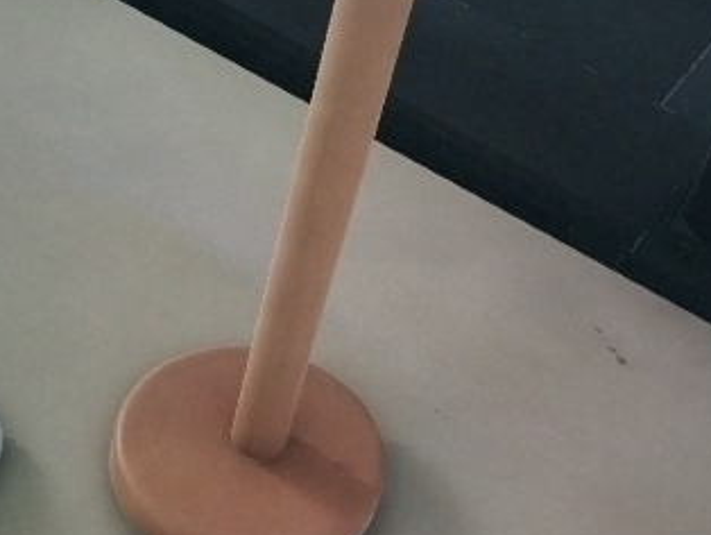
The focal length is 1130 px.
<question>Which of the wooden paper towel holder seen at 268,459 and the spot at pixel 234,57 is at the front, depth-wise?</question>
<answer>the wooden paper towel holder seen at 268,459</answer>
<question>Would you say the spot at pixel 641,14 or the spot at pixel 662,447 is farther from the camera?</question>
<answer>the spot at pixel 641,14</answer>
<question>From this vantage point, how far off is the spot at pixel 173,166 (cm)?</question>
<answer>72.0 cm</answer>
